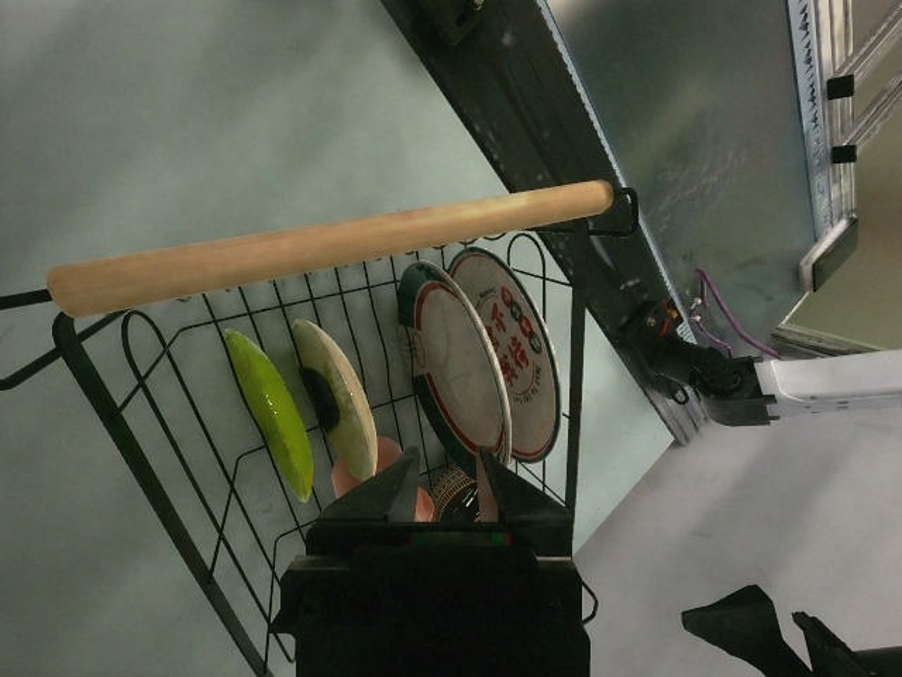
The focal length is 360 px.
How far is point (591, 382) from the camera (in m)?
0.566
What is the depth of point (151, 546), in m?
0.366
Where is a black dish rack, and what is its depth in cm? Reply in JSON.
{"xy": [260, 253], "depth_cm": 14.0}
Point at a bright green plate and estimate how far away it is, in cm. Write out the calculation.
Location: (265, 375)
Opposite edges: (237, 331), (311, 486)
Span in the image = sqrt((311 - 237)^2 + (486 - 331)^2) = 172 px
Physical span ≈ 12.3 cm
Depth = focal length * physical span / span in the image = 360 * 12.3 / 172 = 25.7 cm
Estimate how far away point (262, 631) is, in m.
0.463
